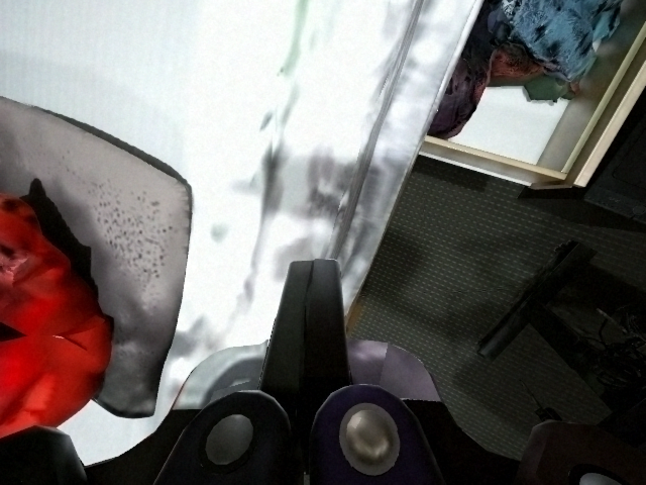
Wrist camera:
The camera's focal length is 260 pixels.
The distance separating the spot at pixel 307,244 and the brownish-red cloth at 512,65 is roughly 25 in.
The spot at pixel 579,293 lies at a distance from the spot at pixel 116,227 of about 61 in.
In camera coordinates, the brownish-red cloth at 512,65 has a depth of 21 in.
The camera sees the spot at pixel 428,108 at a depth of 9 in.
